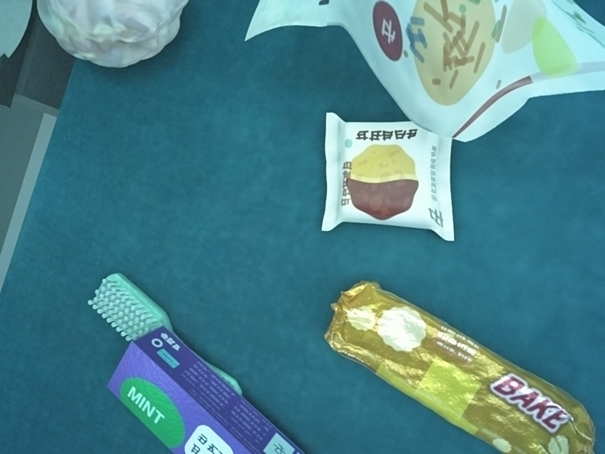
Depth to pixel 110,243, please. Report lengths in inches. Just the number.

15.8

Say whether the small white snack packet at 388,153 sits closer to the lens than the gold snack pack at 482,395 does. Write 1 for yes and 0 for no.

0

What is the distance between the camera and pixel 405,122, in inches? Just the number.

12.7

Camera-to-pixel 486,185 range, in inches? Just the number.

12.8

